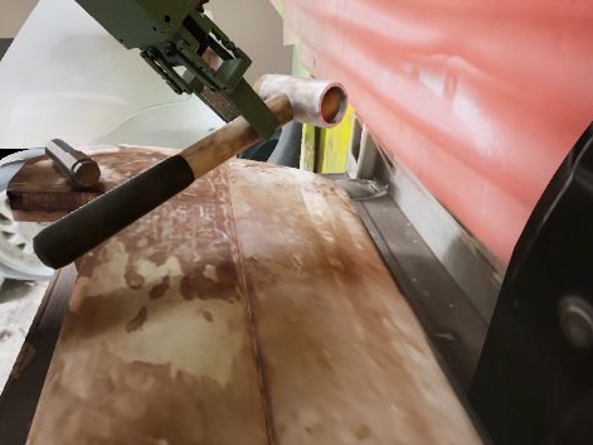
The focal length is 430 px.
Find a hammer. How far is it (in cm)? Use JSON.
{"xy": [67, 237], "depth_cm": 32.0}
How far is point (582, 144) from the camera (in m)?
0.313
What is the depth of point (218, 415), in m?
0.280
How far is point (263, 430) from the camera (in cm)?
27.8
